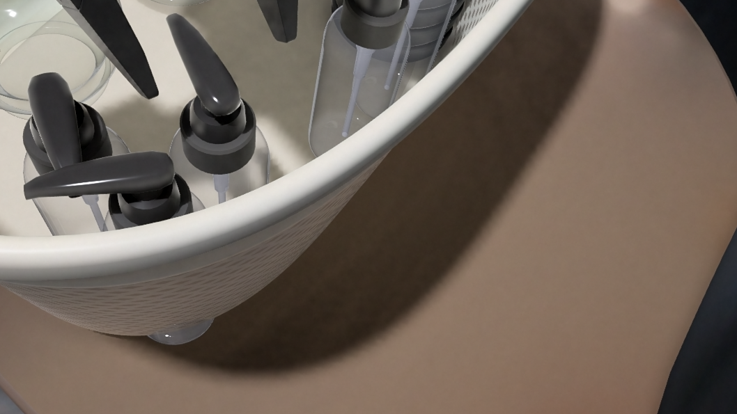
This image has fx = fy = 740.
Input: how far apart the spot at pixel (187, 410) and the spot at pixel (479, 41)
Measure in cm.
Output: 23.4
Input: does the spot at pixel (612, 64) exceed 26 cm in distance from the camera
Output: Yes.
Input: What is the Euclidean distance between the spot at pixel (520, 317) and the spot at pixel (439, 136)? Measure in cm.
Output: 11.3
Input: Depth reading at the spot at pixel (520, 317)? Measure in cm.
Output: 38.3
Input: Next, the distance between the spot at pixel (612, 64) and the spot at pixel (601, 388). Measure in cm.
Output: 20.8
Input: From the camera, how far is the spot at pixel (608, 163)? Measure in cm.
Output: 43.4
